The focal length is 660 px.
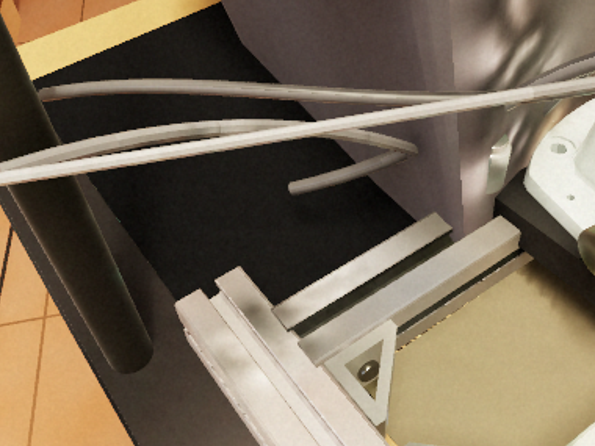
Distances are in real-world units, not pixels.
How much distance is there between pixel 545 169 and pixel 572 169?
0.50 inches

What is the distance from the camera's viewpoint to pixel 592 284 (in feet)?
1.014

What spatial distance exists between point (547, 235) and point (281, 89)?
0.551 feet

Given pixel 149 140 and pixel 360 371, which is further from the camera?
pixel 360 371

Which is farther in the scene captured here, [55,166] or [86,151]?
[86,151]

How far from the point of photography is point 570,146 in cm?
35.0

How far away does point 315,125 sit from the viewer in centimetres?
19.4

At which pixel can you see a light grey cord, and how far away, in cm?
(555, 89), 19.4 cm

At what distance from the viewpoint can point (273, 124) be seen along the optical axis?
0.829 feet

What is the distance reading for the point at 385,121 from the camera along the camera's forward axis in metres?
0.195

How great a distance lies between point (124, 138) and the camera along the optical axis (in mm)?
218

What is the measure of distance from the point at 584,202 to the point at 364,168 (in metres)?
0.111

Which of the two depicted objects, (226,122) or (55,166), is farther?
(226,122)

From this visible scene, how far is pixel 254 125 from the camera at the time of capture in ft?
0.812

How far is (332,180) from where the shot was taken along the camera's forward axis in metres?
0.364

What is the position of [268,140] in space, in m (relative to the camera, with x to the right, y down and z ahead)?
(-0.008, -0.024, 0.194)

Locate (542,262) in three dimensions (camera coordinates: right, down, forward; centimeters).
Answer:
(12.3, 2.0, 33.3)
